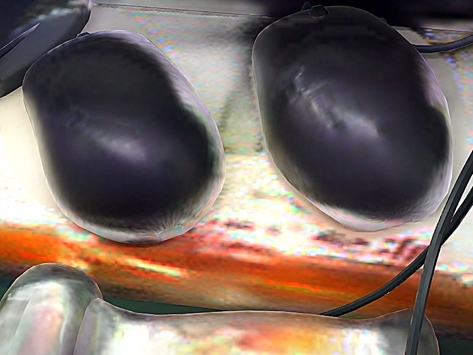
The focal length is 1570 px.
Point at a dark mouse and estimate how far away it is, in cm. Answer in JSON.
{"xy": [144, 180], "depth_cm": 52.0}
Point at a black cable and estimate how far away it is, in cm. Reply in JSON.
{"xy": [423, 290], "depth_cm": 39.1}
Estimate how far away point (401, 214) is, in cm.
52.2
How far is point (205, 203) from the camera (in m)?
0.530
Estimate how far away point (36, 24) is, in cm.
60.5
